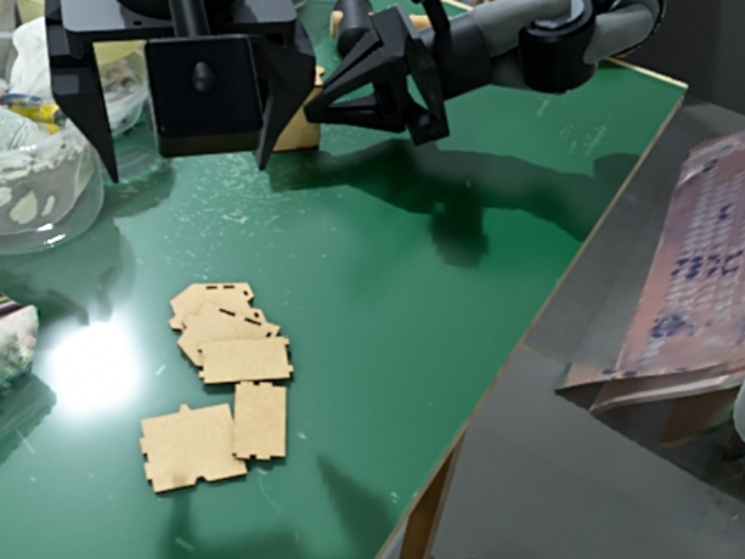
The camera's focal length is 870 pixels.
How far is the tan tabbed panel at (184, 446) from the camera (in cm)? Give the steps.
Physical span ≈ 5.4 cm
Edges: (143, 455), (233, 436)
Apparent span = √((233 - 143)² + (455 - 436)²) = 92 px
Depth = focal length × physical span / apparent span = 870 × 5.4 / 92 = 51.1 cm
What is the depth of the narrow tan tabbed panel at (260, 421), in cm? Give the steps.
Physical span ≈ 3.1 cm
Edges: (233, 421), (285, 421)
Apparent span = 285 - 233 = 52 px
Depth = focal length × physical span / apparent span = 870 × 3.1 / 52 = 51.9 cm
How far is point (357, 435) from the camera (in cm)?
53.2
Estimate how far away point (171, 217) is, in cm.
64.6
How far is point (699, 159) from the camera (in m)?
2.16
